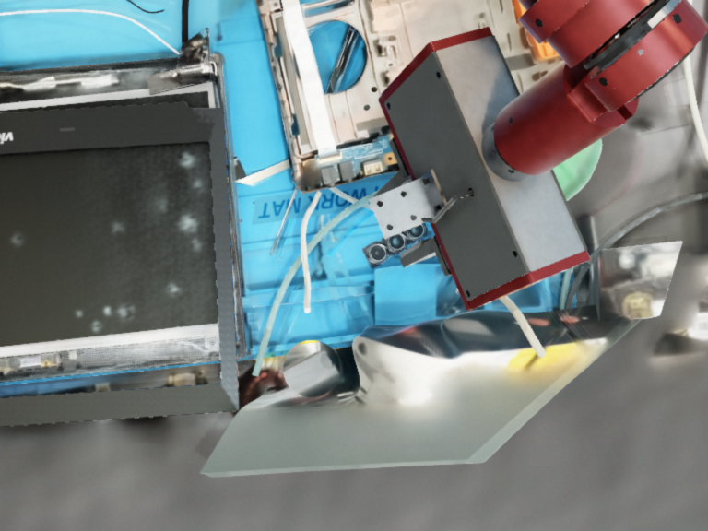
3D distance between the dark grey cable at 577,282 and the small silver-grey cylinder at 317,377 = 20.9 cm
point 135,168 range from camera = 77.3 cm
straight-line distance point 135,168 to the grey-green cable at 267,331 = 16.1 cm
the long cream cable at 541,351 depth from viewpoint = 68.5 cm
